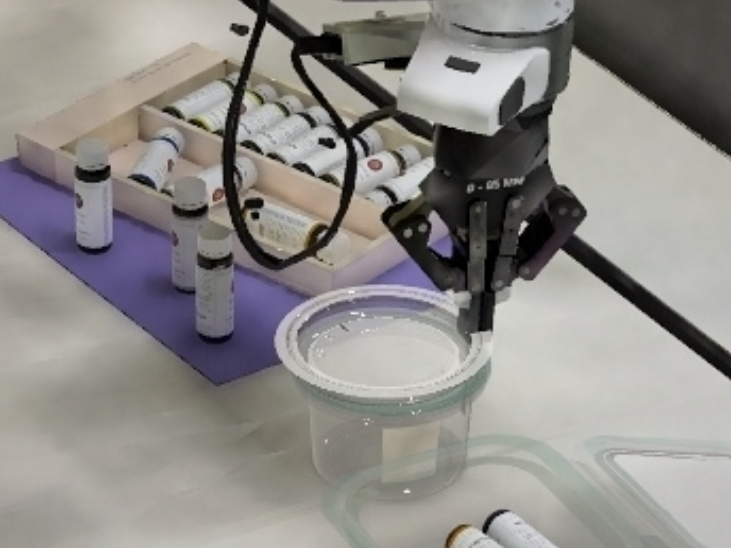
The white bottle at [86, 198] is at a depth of three hundred two centimetres.
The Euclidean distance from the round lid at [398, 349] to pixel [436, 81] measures twenty-two centimetres.
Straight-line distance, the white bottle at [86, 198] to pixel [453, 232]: thirty-five centimetres.
